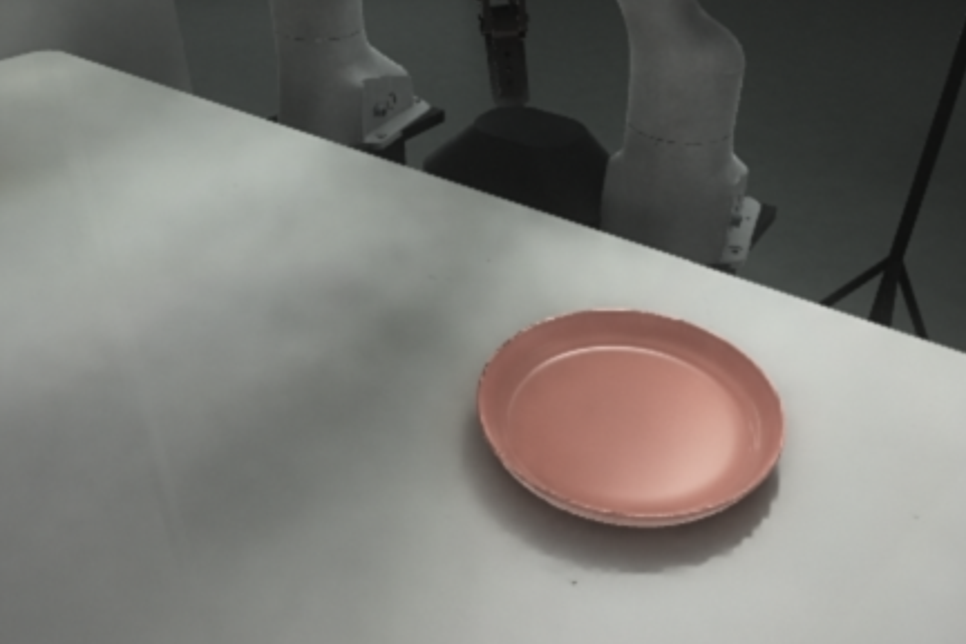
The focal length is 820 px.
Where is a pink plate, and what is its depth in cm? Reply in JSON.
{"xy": [663, 421], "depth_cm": 55.2}
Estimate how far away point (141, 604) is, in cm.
42.3
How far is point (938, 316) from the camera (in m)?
2.025
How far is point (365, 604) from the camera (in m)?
0.430
